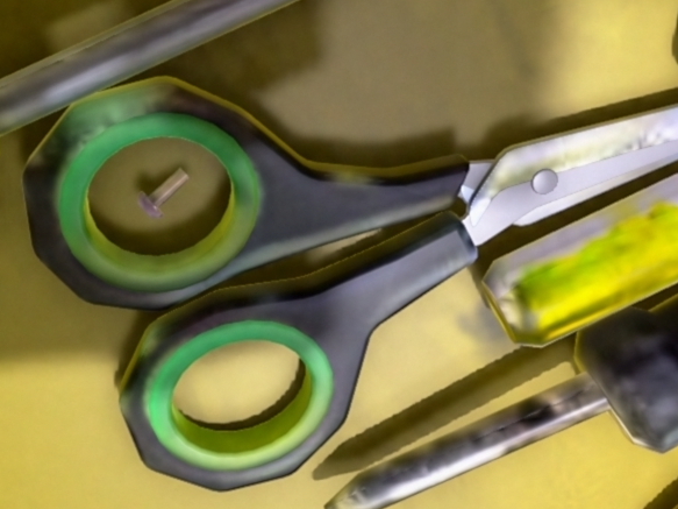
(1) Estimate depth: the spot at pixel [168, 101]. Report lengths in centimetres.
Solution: Maybe 12.0 centimetres.
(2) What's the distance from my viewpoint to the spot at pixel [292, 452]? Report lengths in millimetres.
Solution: The depth is 148 millimetres.
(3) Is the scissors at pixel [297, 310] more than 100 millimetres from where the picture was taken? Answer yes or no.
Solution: yes
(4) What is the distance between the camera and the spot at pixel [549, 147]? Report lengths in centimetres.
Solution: It's about 13.6 centimetres away.
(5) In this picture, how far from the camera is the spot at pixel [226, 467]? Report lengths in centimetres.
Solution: About 14.7 centimetres.
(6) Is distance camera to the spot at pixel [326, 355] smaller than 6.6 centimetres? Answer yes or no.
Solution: no
